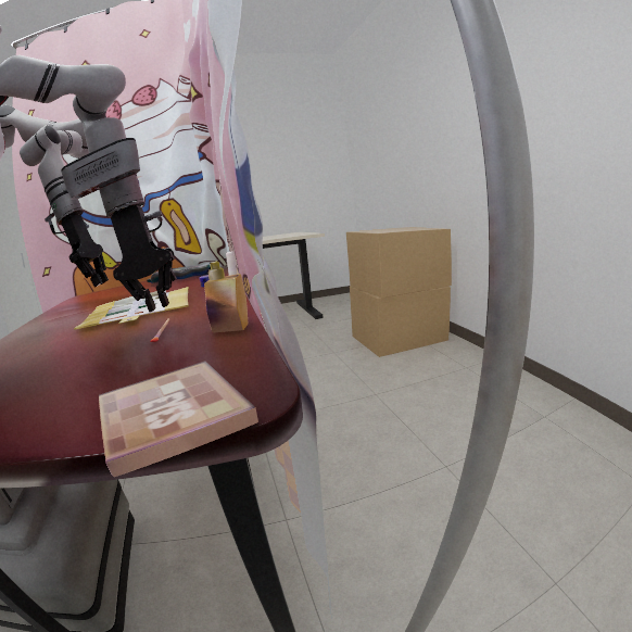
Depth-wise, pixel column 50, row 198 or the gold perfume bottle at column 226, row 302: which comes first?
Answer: The gold perfume bottle at column 226, row 302.
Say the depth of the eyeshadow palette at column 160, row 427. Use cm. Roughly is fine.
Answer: 19 cm.
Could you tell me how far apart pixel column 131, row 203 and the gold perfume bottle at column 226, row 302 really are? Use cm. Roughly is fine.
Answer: 19 cm.
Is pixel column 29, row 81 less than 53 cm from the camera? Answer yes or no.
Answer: Yes.
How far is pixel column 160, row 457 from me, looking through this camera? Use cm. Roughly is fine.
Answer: 18 cm.
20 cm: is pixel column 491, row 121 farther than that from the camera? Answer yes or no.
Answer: No.
